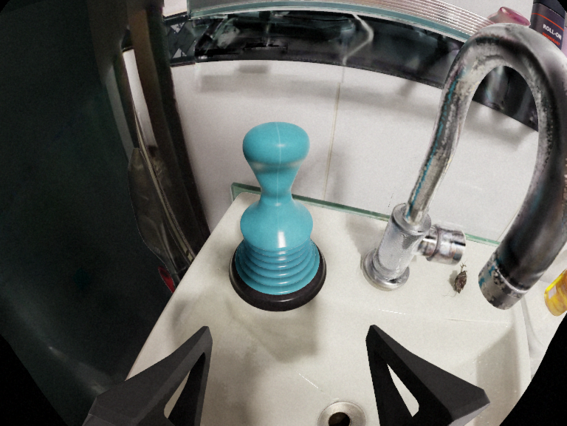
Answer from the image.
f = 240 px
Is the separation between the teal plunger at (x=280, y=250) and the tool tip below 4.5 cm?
No.

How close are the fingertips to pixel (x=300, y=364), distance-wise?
14.0 cm.

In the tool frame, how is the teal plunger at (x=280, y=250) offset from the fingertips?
Left: 0.5 cm, up: 1.9 cm and forward: 6.4 cm.

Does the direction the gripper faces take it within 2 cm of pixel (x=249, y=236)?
No.

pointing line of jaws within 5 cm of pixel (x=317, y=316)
No.

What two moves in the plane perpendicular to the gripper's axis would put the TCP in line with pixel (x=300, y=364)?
Right: 1.5 cm and down: 12.5 cm.

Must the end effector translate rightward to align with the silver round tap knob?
Yes.

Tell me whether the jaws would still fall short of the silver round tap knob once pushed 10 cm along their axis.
No.

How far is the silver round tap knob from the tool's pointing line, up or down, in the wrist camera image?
Up: 1.8 cm.

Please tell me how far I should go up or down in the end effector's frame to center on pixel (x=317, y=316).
Down: 6.8 cm.

